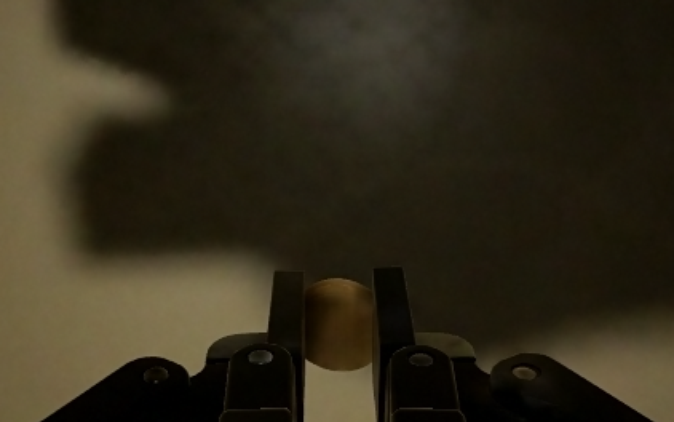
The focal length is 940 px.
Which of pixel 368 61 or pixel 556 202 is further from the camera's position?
pixel 556 202

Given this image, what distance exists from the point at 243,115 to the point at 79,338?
0.349ft

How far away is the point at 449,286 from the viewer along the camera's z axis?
0.335 meters

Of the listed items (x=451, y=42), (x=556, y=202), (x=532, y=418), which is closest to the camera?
(x=532, y=418)

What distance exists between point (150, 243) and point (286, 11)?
94mm

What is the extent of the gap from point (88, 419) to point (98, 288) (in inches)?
7.13

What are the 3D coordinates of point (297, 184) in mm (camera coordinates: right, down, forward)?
(-13, -9, 317)

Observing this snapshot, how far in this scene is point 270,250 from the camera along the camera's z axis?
12.90 inches

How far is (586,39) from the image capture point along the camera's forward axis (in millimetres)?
297

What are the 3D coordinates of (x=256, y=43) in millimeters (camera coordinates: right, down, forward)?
(-25, -53, 296)

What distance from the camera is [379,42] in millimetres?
297

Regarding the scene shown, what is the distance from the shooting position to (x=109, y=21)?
293mm

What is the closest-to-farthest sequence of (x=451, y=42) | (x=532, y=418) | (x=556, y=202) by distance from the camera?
(x=532, y=418), (x=451, y=42), (x=556, y=202)

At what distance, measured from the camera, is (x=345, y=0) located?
0.291 metres

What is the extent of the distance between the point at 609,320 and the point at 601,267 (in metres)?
0.023

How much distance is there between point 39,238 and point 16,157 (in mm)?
31

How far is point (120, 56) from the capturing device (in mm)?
297

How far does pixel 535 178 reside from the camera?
317 millimetres

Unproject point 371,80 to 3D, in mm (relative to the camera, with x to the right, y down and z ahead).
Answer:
(11, -42, 302)

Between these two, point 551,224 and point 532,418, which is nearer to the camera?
point 532,418

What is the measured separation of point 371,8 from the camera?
0.958 ft

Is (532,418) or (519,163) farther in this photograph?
(519,163)
